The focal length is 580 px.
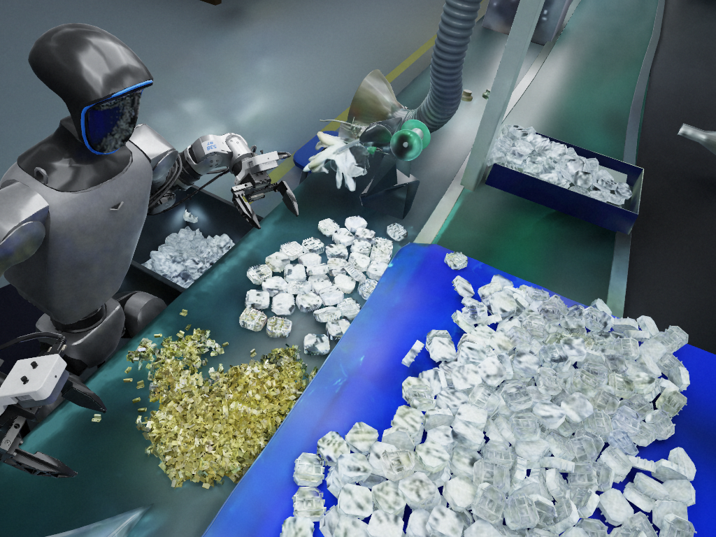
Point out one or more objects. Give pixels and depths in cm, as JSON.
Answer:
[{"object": "whitish block", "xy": [317, 345], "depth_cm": 108.2}]

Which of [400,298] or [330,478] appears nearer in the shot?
[330,478]

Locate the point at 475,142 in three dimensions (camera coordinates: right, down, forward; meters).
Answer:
(0.301, -0.322, 1.486)

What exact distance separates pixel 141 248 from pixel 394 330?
0.985 m

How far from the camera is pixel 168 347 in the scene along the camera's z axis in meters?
1.027

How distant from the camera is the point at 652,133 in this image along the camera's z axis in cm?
208.9

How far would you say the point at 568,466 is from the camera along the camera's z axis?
2.930ft

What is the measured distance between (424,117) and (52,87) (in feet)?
3.047

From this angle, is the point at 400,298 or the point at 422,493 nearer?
the point at 422,493

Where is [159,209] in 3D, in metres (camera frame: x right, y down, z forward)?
(-0.387, -0.115, 1.135)

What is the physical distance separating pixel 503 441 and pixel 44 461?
645 mm

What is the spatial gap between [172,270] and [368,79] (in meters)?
0.793

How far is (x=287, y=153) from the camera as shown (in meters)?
1.117

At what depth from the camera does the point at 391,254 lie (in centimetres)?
130.5

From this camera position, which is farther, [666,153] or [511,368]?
[666,153]

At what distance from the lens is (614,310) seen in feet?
4.183

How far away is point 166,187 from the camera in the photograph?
1.063 meters

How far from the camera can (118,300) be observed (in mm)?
1159
